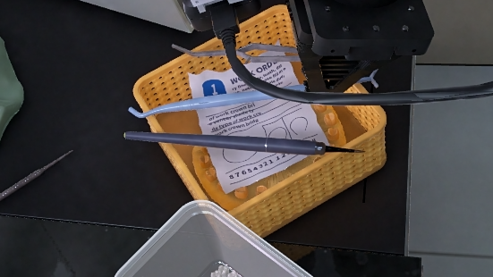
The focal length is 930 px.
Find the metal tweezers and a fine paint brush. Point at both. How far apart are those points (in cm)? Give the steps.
Metal tweezers: pixel (269, 47), depth ≈ 63.6 cm
Fine paint brush: pixel (227, 140), depth ≈ 58.9 cm
Offset in the image plane ≈ 6.7 cm
Depth offset = 63.6 - 58.9 = 4.7 cm
Distance = √(offset in the image plane² + depth offset²) = √(6.7² + 4.7²) = 8.2 cm
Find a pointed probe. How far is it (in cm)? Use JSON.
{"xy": [14, 188], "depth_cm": 65.9}
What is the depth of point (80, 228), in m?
0.63
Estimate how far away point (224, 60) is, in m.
0.67
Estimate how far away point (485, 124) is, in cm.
151.2
